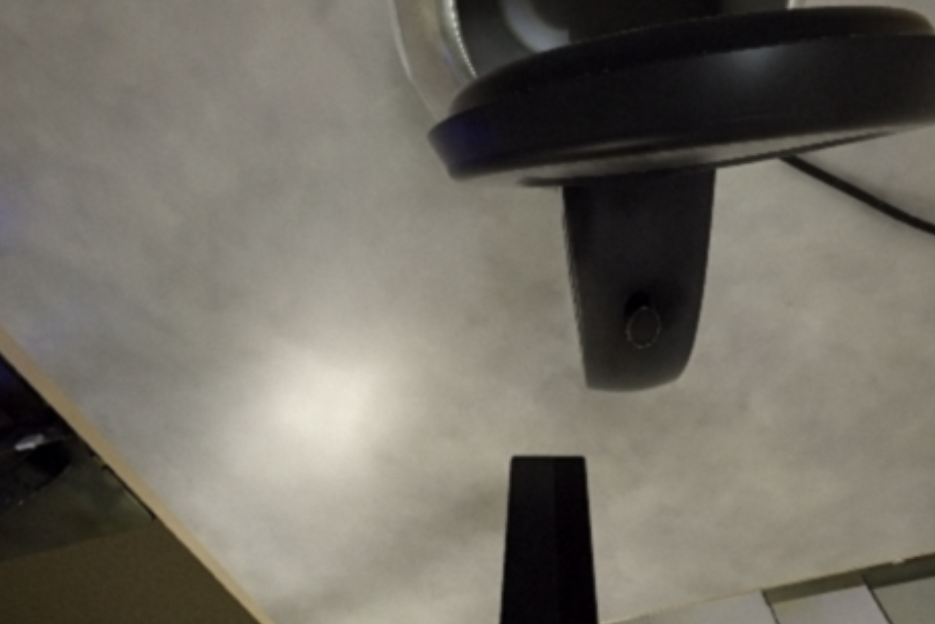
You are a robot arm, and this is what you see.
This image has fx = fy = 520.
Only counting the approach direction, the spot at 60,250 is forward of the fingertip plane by 0.271 metres.
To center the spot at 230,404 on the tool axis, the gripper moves 0.262 metres to the left and 0.226 metres down.
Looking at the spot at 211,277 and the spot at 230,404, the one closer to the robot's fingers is the spot at 211,277.
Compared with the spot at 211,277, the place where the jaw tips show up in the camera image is lower.
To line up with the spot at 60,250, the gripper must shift left.
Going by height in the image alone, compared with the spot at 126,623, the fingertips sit higher.
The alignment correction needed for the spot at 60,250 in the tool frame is 0.343 metres to the left and 0.081 metres down.
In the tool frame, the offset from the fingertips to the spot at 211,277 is 0.244 metres to the left, 0.105 metres down and 0.275 metres forward.
